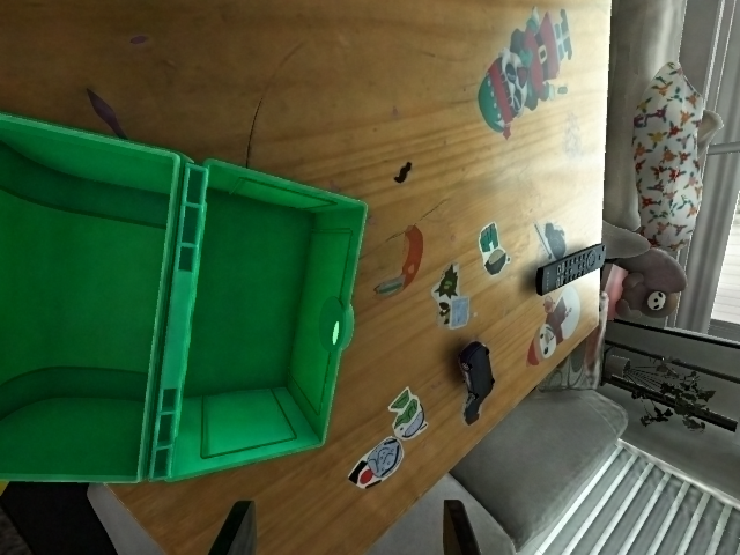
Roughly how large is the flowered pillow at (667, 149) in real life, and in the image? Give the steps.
Physical span ≈ 66.0 cm
Opposite edges: (666, 250), (669, 61)
Span in the image = √((669 - 666)² + (250 - 61)²) = 189 px
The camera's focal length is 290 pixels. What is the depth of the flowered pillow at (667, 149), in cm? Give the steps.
Distance = focal length · physical span / span in the image = 290 · 66.0 / 189 = 101.3 cm
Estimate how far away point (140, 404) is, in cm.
15.4
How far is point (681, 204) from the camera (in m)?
1.08
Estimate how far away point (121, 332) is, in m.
0.15
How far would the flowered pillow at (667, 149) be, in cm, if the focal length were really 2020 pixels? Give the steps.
Distance = focal length · physical span / span in the image = 2020 · 66.0 / 189 = 705.4 cm
